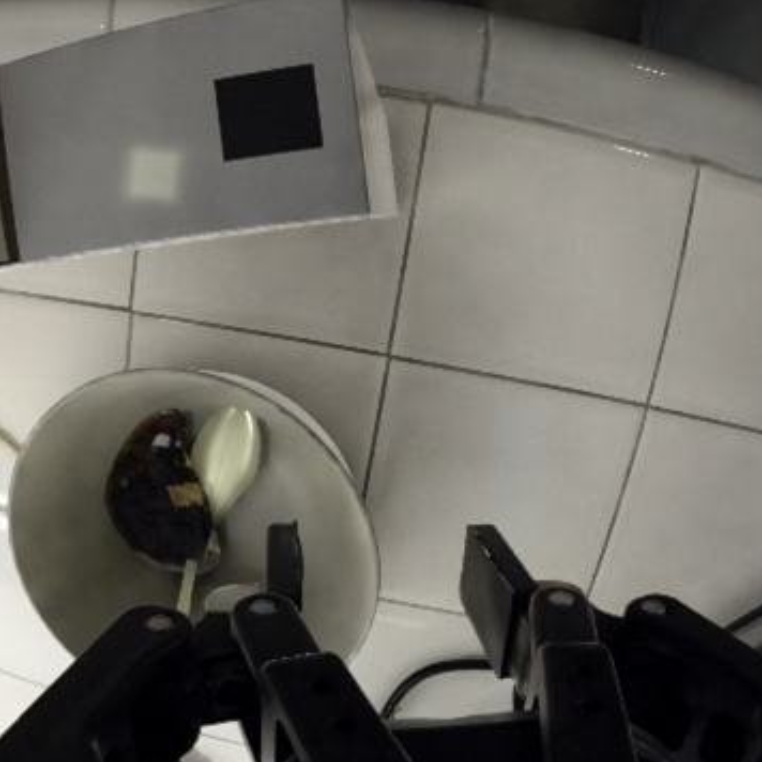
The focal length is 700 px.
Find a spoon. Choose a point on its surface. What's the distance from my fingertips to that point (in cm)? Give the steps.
Where the fingertips would meet: pixel (379, 554), depth ~ 17.2 cm
Spoon: pixel (225, 444), depth ~ 29.4 cm
Forward = object depth - fingertip depth = 29.4 - 17.2 = 12.2 cm
Right of the fingertips ~ -5.2 cm
Down from the fingertips ~ -2.2 cm
Distance = sqrt(forward**2 + right**2 + down**2) = sqrt(12.2**2 + (-5.2)**2 + (-2.2)**2) = 13.4 cm
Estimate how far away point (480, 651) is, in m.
0.311
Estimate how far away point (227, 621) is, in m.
0.127
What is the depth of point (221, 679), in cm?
11.5
